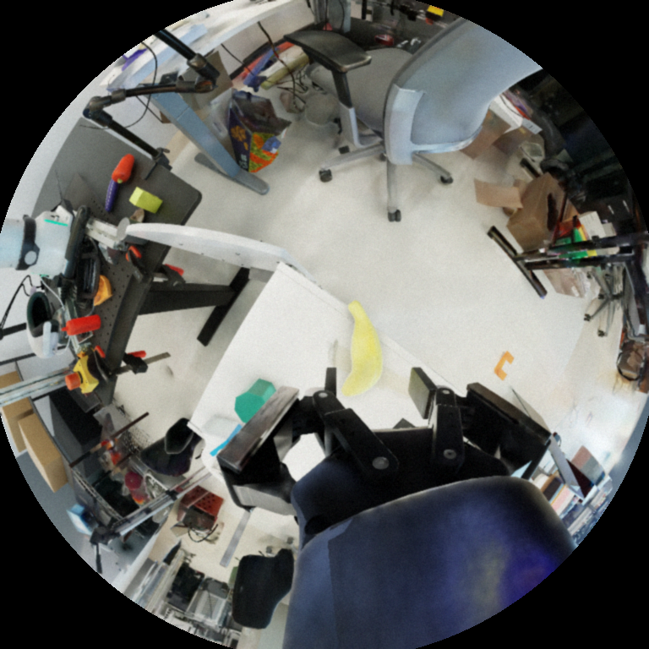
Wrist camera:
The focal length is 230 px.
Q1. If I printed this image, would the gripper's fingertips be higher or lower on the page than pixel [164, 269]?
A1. lower

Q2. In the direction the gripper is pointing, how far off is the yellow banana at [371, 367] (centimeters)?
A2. about 4.2 cm

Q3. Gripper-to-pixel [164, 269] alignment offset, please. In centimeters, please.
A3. left 37.2 cm / up 9.4 cm

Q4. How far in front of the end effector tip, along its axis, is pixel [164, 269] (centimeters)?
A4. about 23.0 cm

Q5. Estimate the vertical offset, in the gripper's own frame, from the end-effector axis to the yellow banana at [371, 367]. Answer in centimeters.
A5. down 1.2 cm

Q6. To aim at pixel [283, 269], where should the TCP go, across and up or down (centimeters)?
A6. left 8.2 cm / up 7.6 cm

